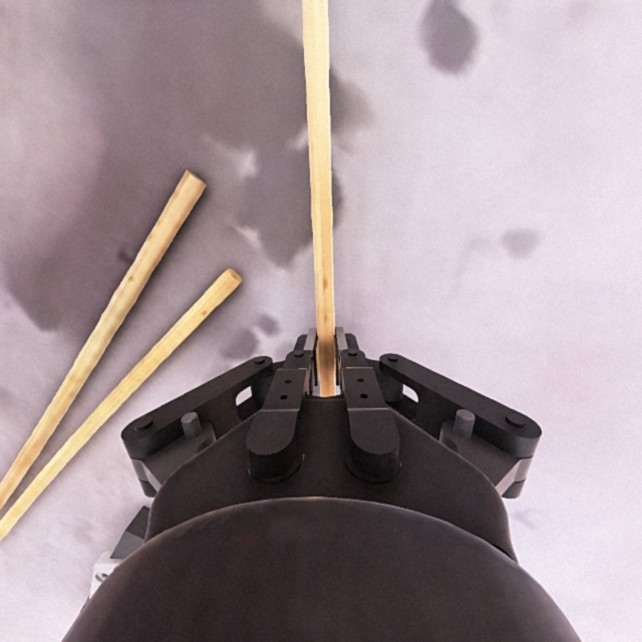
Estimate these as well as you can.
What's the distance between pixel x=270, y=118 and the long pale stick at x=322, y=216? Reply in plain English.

The distance is about 8.7 centimeters.

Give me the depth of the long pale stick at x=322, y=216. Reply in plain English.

Maybe 11.7 centimeters.

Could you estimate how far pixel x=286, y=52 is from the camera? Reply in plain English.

Roughly 13.9 centimeters from the viewpoint.

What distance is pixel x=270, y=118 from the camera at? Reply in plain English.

Its depth is about 14.8 centimeters.

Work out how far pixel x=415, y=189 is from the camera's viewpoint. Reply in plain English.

15.5 centimeters or so.

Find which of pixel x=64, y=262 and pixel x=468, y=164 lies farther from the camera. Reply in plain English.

Pixel x=64, y=262, I'd say.

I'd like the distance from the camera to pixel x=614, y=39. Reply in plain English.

I'd estimate 13.1 centimeters.

